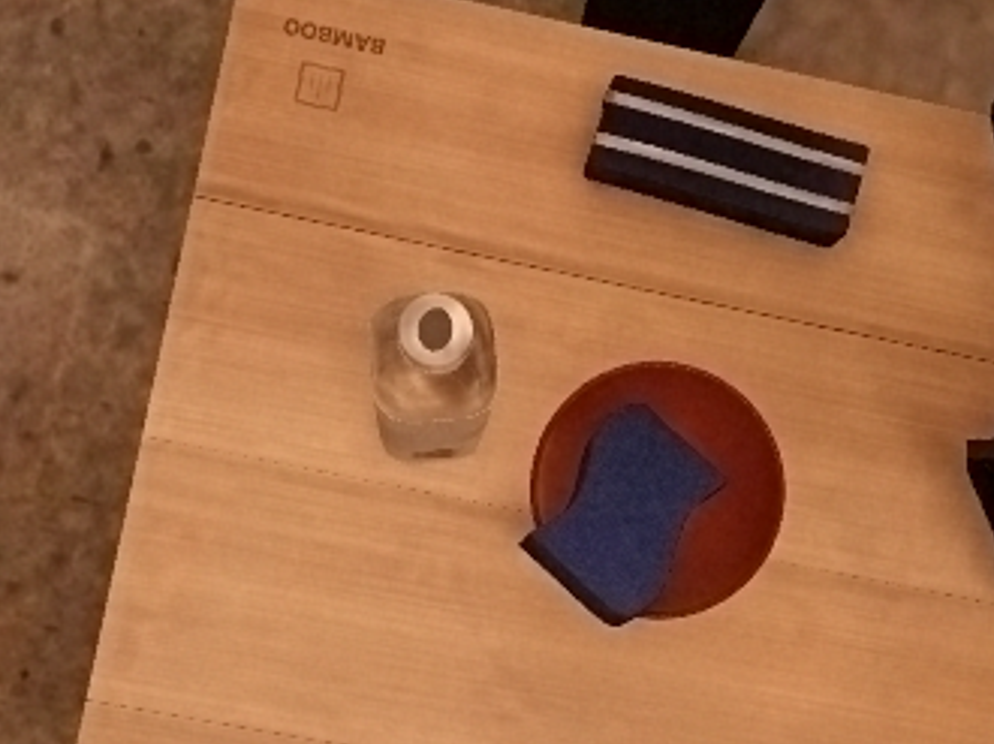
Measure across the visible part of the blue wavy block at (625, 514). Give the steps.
Real size ~ 6.7 cm
Opposite edges: (575, 480), (676, 548)
Size in pixels = sqrt((676 - 575)**2 + (548 - 480)**2) = 122 px
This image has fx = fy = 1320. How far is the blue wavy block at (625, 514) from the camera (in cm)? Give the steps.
Distance from the camera = focal length * real size / size in pixels = 1320 * 6.7 / 122 = 72.5 cm
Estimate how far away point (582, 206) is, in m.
0.80
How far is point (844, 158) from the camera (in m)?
0.79
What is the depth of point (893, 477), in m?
0.81
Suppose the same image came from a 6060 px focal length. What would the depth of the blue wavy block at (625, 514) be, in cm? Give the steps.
Distance from the camera = focal length * real size / size in pixels = 6060 * 6.7 / 122 = 332.8 cm
